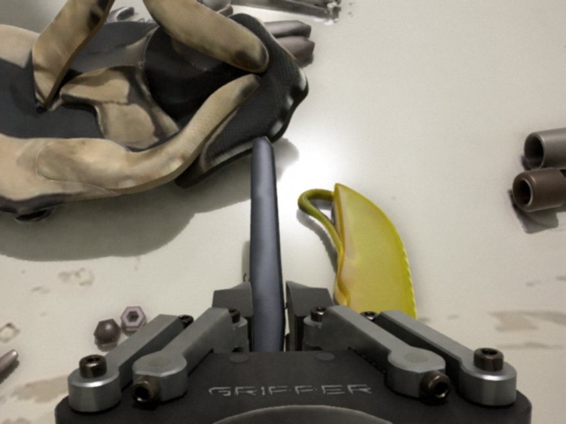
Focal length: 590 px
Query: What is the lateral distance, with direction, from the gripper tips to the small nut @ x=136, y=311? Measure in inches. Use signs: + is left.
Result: 2.3
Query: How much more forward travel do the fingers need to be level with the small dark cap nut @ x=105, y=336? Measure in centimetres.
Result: 2.2
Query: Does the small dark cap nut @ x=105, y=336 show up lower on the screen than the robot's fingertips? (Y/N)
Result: Y.
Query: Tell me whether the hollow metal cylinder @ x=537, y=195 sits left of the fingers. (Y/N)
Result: N.
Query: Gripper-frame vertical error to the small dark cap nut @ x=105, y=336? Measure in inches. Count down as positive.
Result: 1.2
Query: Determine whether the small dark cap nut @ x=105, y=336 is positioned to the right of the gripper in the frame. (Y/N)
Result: N.
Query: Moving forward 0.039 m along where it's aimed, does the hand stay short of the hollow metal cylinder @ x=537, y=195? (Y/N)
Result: Y.
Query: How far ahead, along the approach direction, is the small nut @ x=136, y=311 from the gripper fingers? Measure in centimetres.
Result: 3.1
